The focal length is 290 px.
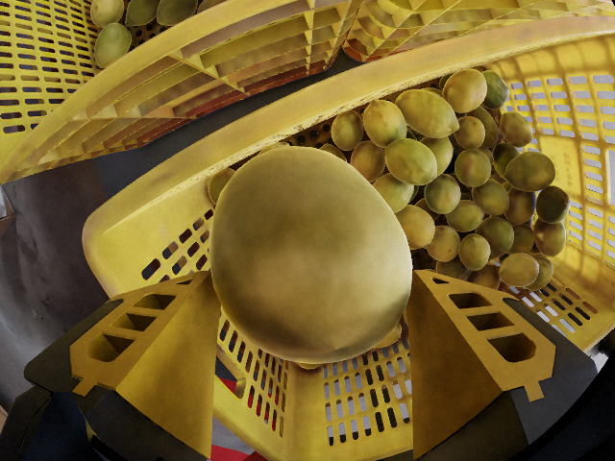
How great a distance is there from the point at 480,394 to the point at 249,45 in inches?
8.59

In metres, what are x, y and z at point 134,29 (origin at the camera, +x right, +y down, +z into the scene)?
(-0.265, -0.308, 0.308)

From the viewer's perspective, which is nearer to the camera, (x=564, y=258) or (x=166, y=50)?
(x=166, y=50)

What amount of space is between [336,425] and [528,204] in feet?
1.302

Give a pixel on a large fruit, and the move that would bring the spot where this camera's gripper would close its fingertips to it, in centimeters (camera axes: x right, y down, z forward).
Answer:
(287, 237), offset (-0.7, -1.6, -3.0)

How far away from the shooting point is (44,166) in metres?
0.192

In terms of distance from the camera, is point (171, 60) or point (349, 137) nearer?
point (171, 60)

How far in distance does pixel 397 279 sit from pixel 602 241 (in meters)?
0.386

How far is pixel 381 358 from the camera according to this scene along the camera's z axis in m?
0.369

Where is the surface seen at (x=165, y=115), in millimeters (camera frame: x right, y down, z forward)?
(-153, -124, 269)

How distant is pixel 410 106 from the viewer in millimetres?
281

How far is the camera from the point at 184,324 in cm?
6.9

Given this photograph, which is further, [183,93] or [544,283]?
[544,283]

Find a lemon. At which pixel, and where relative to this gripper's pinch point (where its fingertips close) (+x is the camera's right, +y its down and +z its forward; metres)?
(403, 164), offset (0.097, -0.086, 0.185)

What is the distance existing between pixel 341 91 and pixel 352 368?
14.45 inches

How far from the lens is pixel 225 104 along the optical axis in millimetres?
355

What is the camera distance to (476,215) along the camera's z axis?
332mm

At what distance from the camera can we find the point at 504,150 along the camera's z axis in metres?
0.338

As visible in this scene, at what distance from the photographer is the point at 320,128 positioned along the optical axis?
37.2 cm
